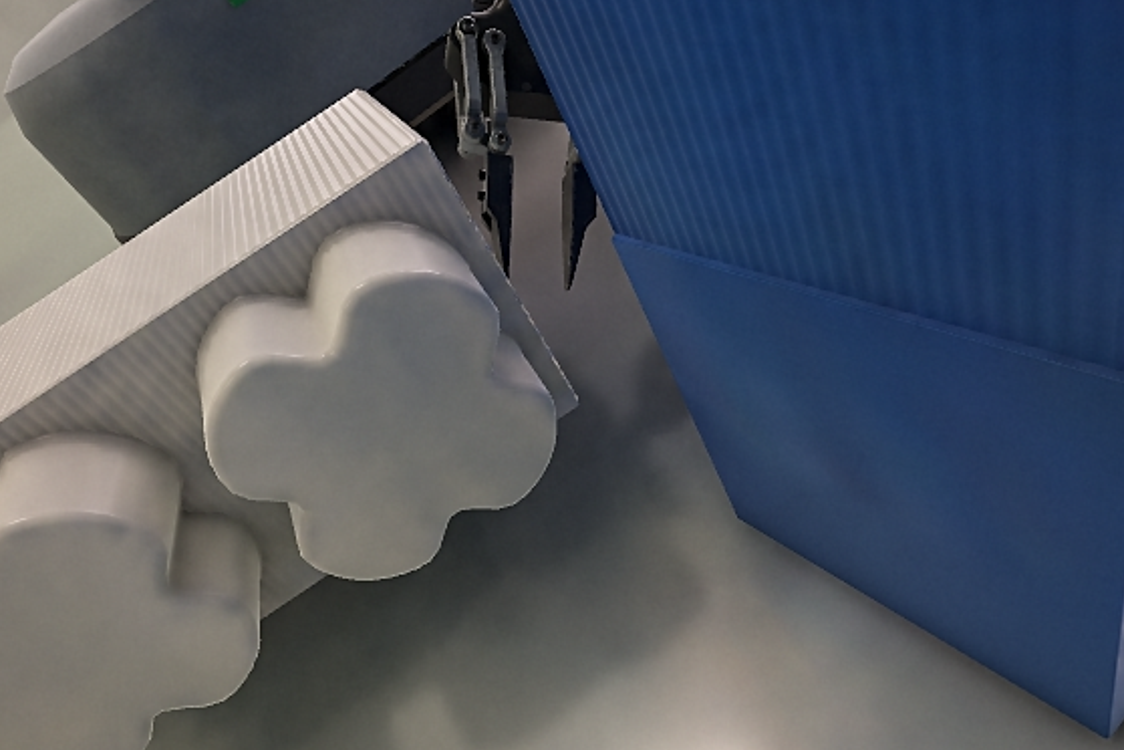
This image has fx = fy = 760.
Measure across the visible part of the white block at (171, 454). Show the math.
Actual span ≈ 19.8 cm
Edges: (60, 286), (275, 610)
Apparent span = sqrt((275 - 60)^2 + (610 - 286)^2) = 389 px
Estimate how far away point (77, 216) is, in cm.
147.9
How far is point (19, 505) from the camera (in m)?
0.263
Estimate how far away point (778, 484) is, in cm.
28.1
